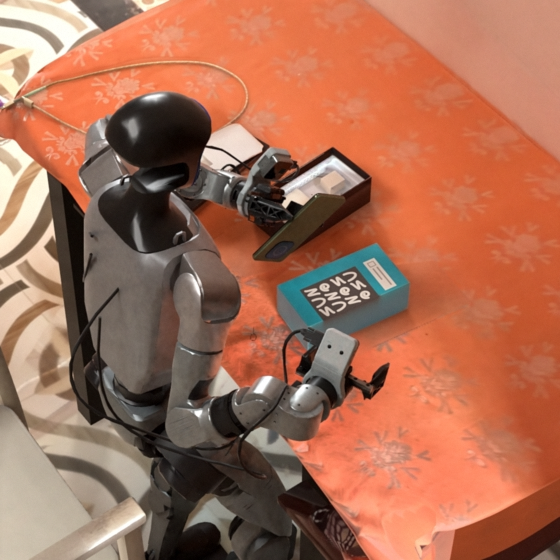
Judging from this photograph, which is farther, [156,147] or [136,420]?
[136,420]

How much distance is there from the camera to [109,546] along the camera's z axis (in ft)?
9.443

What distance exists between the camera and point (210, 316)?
95.08 inches

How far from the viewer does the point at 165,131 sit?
7.672 ft

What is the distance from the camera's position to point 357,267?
9.097ft

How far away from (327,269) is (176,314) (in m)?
0.361

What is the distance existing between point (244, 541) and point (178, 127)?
0.890 meters

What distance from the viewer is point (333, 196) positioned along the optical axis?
266.1cm

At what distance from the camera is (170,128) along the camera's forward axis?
7.682 feet

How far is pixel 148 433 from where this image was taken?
2565mm

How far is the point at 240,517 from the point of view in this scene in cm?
286.7

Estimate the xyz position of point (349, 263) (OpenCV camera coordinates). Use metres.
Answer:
(0.111, -0.027, 2.778)

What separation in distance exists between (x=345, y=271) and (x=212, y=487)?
398 millimetres

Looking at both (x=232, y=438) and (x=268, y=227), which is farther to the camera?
(x=268, y=227)

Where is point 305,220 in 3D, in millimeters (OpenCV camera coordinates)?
(38, -91, 2677)

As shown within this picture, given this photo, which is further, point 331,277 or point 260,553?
point 260,553

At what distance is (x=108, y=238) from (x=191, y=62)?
0.784 metres
